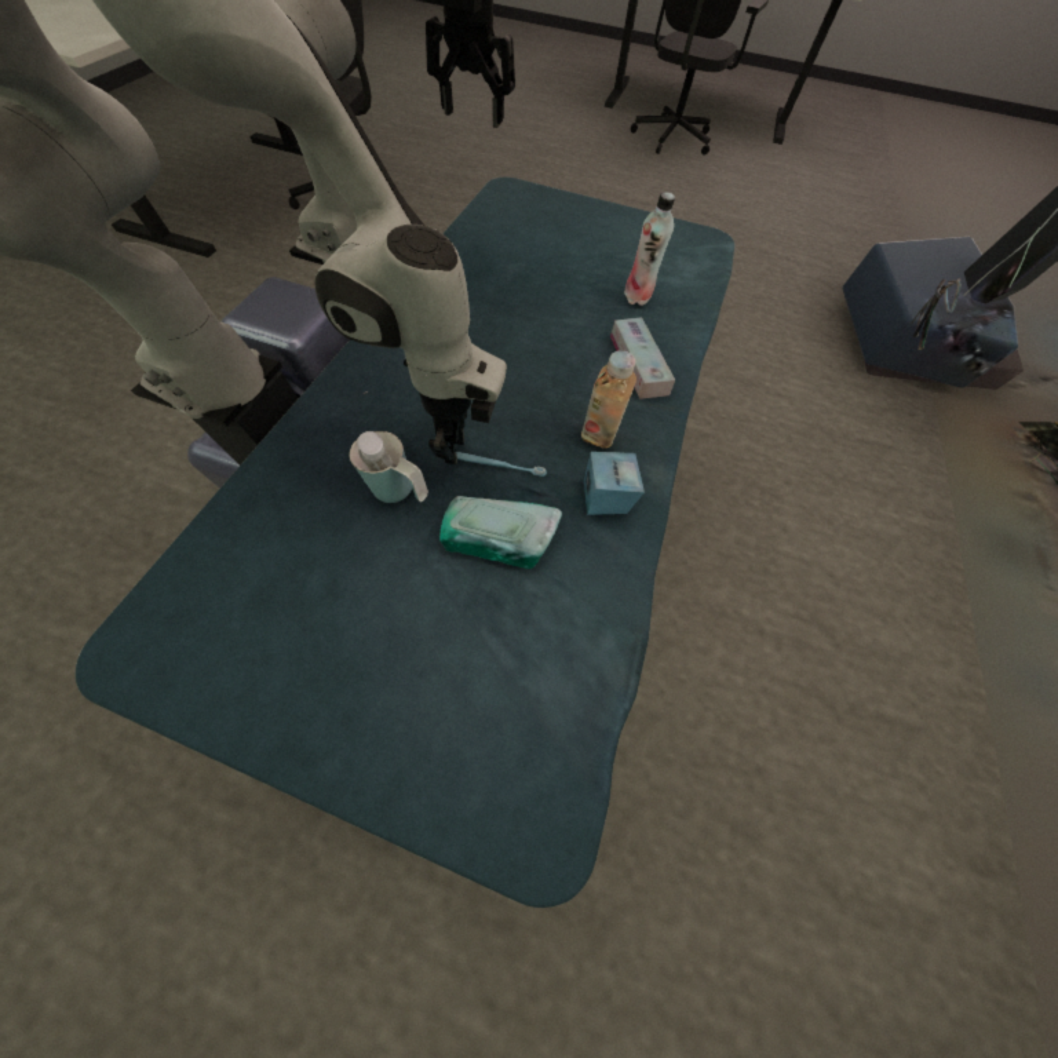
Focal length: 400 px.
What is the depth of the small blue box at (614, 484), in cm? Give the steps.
Real size ≈ 10.5 cm
Endpoints: (614, 451), (614, 513)
Size in the image = 513 - 451 = 62 px
Distance = focal length * real size / size in the image = 400 * 10.5 / 62 = 67.7 cm
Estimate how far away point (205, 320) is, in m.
0.65
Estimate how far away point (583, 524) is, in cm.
68.1
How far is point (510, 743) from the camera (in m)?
0.53
